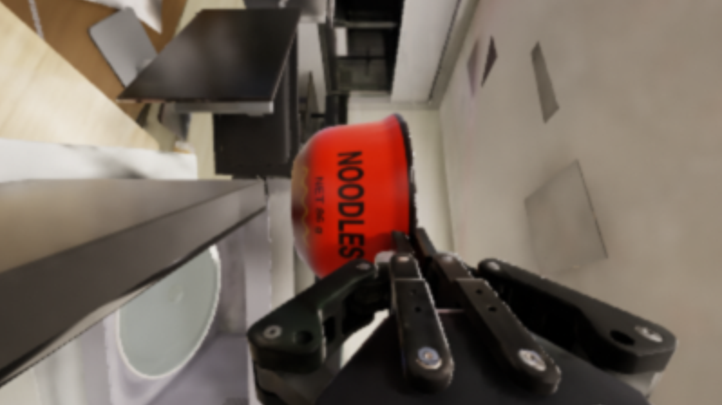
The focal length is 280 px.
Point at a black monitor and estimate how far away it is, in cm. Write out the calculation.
Position in the image: (209, 55)
Edges: (101, 54), (287, 54)
Span in the image = 287 - 101 = 186 px
Actual span: about 51.2 cm
Depth = focal length * actual span / span in the image = 280 * 51.2 / 186 = 77.1 cm
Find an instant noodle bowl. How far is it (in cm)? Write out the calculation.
Position in the image: (368, 160)
Edges: (291, 210), (415, 182)
Span in the image = sqrt((415 - 291)^2 + (210 - 182)^2) = 127 px
Actual span: about 8.0 cm
Depth = focal length * actual span / span in the image = 280 * 8.0 / 127 = 17.6 cm
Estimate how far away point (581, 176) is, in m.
1.64
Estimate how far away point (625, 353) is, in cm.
7.6
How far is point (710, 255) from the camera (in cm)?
103.3
